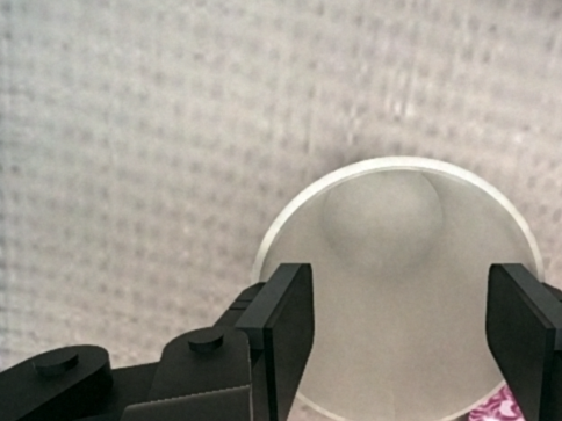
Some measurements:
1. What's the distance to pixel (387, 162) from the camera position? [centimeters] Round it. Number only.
10
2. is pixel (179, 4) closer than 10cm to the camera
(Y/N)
N
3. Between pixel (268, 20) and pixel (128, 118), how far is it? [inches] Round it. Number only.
3
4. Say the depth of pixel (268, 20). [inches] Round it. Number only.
8
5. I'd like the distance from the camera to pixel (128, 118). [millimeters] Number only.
219
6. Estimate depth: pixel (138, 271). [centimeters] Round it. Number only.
23
